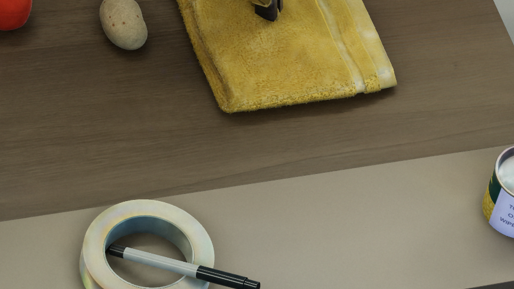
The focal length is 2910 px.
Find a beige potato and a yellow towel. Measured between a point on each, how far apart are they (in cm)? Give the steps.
Beige potato: pixel (128, 25), depth ≈ 281.1 cm
Yellow towel: pixel (325, 53), depth ≈ 284.1 cm
Offset in the image plane ≈ 19.2 cm
Depth offset = 284.1 − 281.1 = 3.0 cm
Distance = √(offset in the image plane² + depth offset²) = √(19.2² + 3.0²) = 19.4 cm
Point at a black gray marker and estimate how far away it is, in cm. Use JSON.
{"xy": [159, 264], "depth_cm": 248.1}
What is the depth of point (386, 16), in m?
2.93
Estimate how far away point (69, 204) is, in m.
2.70
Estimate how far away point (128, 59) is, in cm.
282.6
